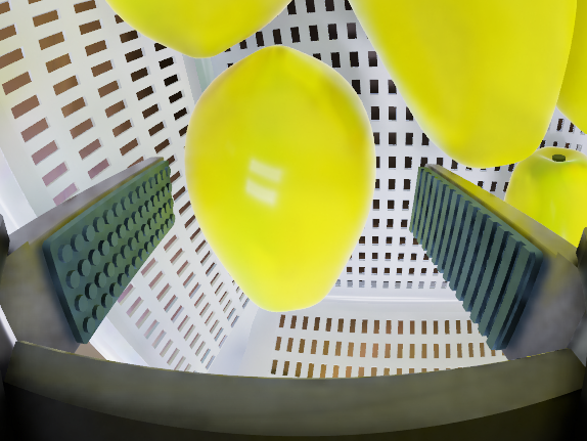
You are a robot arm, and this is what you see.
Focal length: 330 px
far object the surface at x=267, y=252 vs the surface at x=413, y=280	The surface at x=413, y=280
the yellow papaya near x=313, y=179–the surface at x=446, y=50 distance	4.7 centimeters
the yellow papaya near x=313, y=179 z distance from camera	8.7 centimeters
range to the surface at x=157, y=350	13.0 centimeters
the surface at x=301, y=53 vs the surface at x=159, y=360 farther	The surface at x=159, y=360
the surface at x=439, y=213 distance from viewpoint	8.4 centimeters
depth to the surface at x=446, y=50	6.1 centimeters
